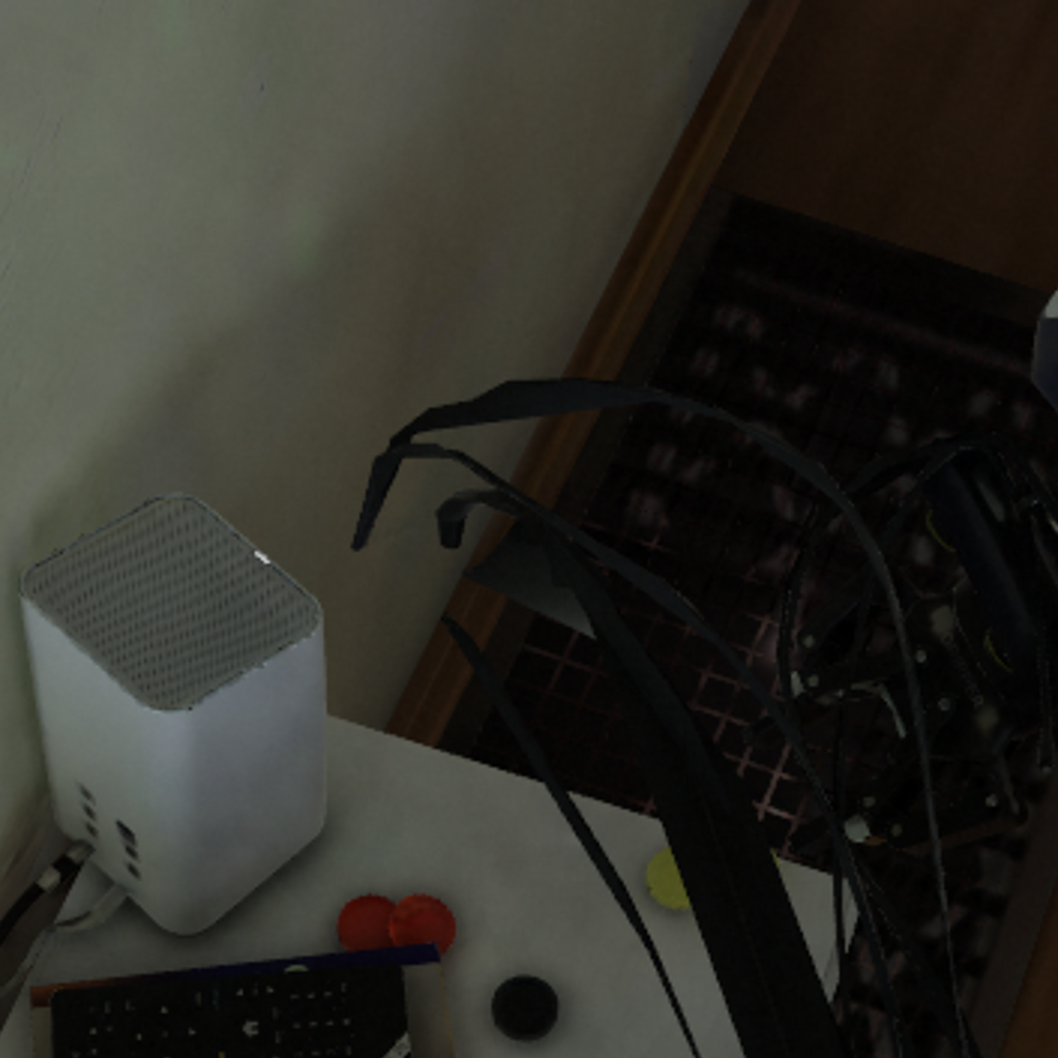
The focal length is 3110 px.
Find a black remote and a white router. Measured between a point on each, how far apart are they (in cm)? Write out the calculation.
Black remote: at (163, 1050), depth ≈ 139.2 cm
White router: at (136, 723), depth ≈ 132.4 cm
Offset in the image plane ≈ 15.1 cm
Depth offset = 139.2 - 132.4 = 6.8 cm
Total distance = √(offset in the image plane² + depth offset²) = √(15.1² + 6.8²) = 16.6 cm
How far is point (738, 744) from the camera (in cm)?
229.3
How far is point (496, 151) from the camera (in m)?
1.970
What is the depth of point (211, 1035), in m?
1.398
